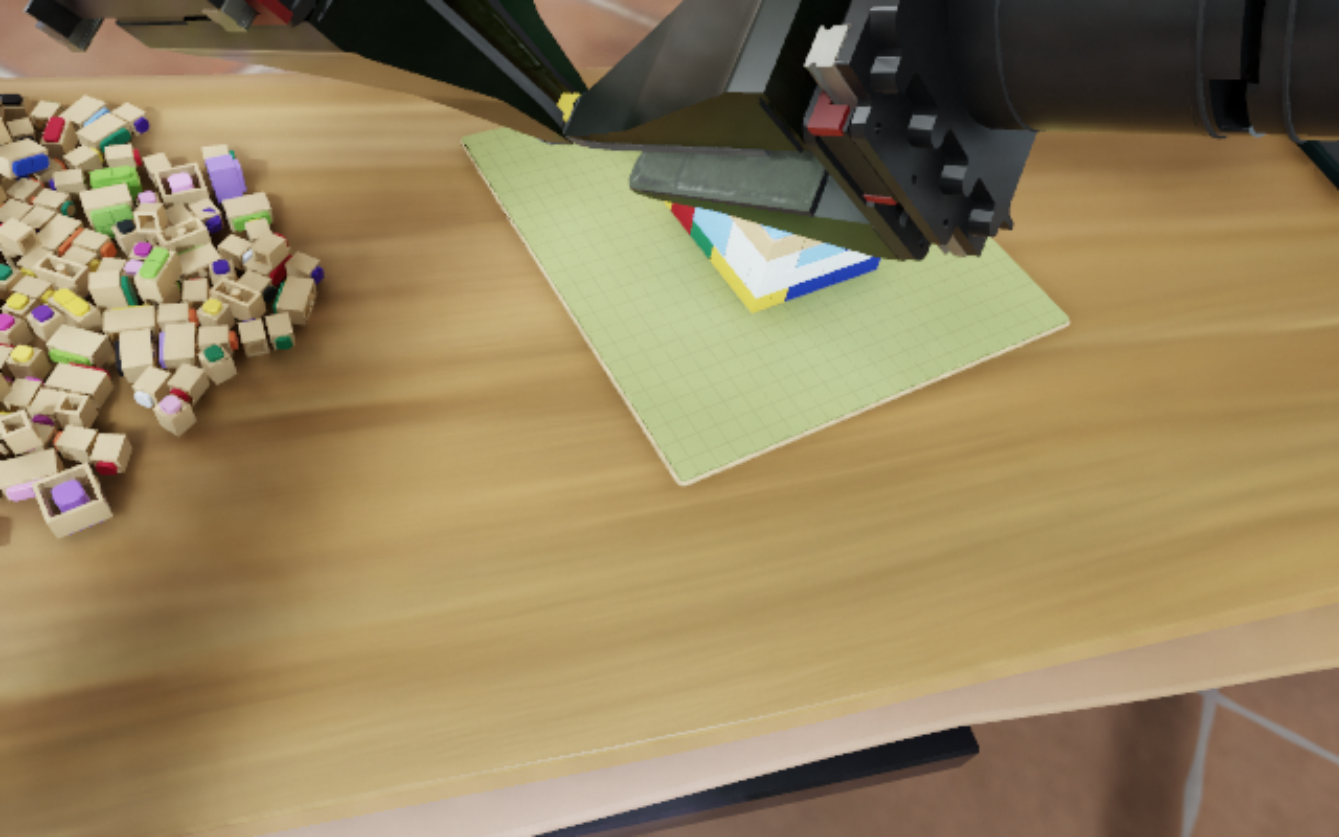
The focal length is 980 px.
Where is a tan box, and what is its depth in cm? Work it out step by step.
Location: (63, 496)
Endpoints: (60, 472), (83, 529)
Size in pixels = sqrt((83 - 60)^2 + (529 - 472)^2) = 61 px
Actual size ≈ 1.9 cm
Depth = focal length * actual size / size in pixels = 980 * 1.9 / 61 = 30.5 cm
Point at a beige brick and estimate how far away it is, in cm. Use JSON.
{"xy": [132, 358], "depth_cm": 33.0}
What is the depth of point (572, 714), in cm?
28.9
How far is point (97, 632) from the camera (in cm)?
28.4
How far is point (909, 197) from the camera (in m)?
0.212
